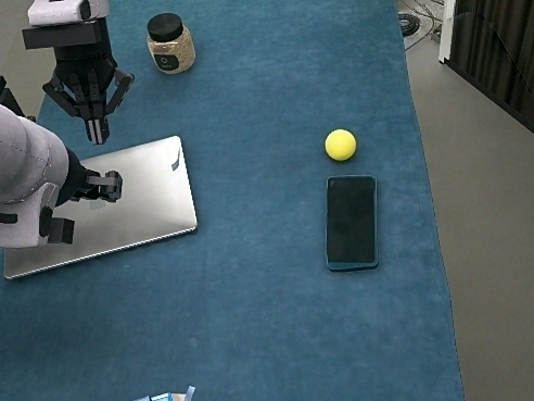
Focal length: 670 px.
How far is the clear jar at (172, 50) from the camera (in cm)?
129.2
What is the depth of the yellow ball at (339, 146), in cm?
111.7
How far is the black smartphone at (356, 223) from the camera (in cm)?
101.2
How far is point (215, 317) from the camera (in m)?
0.96
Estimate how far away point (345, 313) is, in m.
0.94
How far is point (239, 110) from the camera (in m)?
1.23
